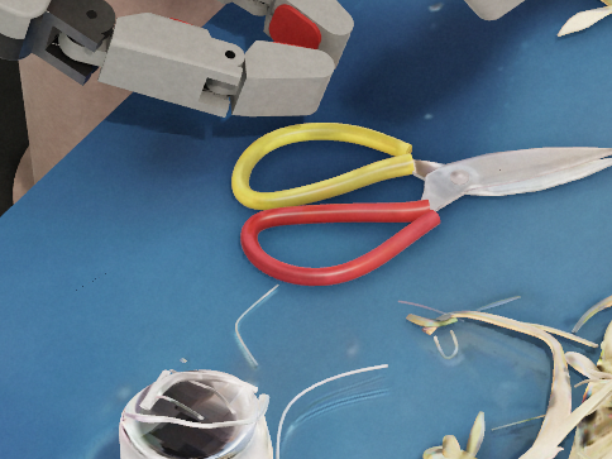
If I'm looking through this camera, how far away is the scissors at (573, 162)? approx. 2.10 m
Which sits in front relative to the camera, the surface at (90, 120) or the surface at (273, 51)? the surface at (273, 51)
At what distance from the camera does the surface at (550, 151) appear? approx. 2.10 m
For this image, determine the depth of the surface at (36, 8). approx. 2.03 m
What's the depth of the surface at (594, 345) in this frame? approx. 2.01 m
